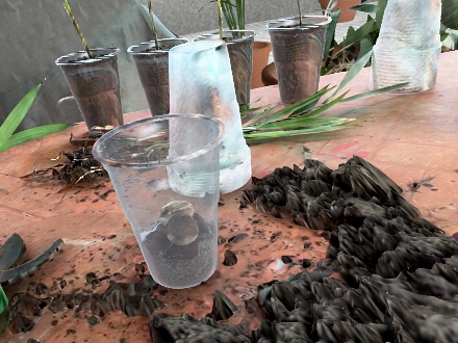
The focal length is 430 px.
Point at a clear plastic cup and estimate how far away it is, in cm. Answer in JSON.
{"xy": [178, 166], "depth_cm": 21.0}
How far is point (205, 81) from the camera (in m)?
0.32
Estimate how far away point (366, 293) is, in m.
0.20
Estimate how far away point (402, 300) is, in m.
0.20
